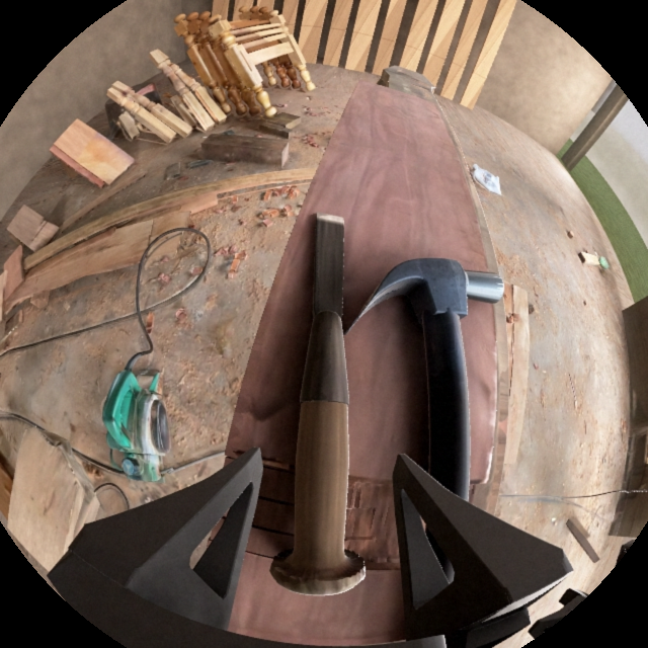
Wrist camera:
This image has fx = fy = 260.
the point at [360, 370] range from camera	156 mm
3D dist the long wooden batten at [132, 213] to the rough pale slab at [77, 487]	809 mm
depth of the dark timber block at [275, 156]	834 mm
